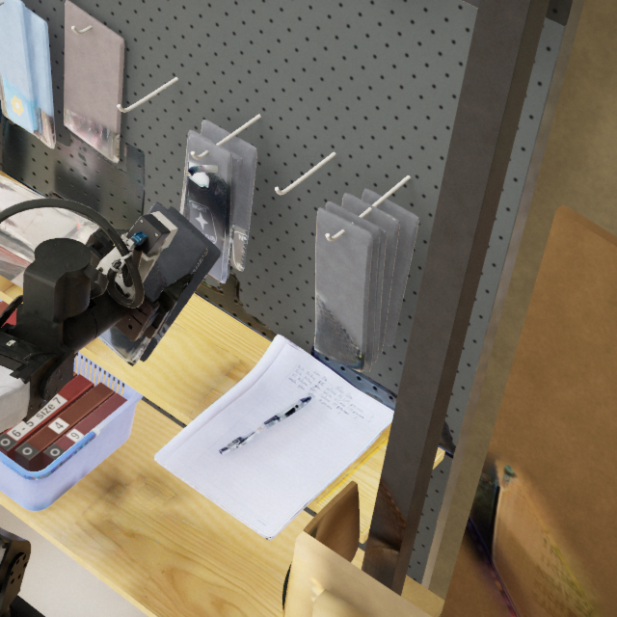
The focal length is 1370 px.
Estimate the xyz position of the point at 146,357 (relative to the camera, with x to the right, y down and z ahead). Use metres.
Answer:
(-0.194, 0.058, 1.639)

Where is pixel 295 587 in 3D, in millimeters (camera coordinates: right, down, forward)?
(-14, 298, 1468)

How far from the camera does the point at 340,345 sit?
1546 millimetres

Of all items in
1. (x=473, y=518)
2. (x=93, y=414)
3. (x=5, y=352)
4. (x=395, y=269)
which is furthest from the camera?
(x=93, y=414)

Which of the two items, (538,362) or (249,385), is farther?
(249,385)

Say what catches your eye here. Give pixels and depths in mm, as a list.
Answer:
- open white notebook (273, 497): 1625 mm
- bagged case (98, 120): 1782 mm
- blue plastic basket (62, 472): 1914 mm
- red box (83, 407): 1988 mm
- hanging cases (361, 262): 1443 mm

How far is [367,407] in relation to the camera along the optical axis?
173.1 cm

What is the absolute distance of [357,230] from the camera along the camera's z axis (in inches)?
55.87

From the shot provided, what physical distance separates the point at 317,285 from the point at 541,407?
0.923 ft

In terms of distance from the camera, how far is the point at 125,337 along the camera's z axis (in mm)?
1610

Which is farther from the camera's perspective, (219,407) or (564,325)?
(219,407)

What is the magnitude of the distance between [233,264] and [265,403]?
0.179 meters

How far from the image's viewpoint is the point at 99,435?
76.65 inches

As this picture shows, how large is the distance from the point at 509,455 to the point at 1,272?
0.723 metres

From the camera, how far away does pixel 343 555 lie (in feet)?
5.168

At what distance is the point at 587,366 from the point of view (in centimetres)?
143.7

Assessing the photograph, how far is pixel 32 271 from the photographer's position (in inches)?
52.41

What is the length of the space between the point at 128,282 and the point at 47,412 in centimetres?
61.3
